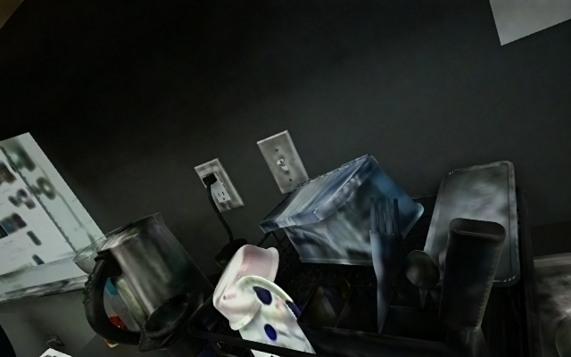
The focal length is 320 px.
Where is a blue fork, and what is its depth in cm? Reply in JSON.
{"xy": [388, 248], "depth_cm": 28.9}
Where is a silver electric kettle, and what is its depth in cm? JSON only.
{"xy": [144, 285], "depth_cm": 55.2}
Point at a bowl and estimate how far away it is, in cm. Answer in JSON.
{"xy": [255, 261], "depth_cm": 42.8}
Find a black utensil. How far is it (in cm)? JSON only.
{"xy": [459, 297], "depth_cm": 18.7}
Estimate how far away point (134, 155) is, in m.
0.716
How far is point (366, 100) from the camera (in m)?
0.485
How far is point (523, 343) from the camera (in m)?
0.327
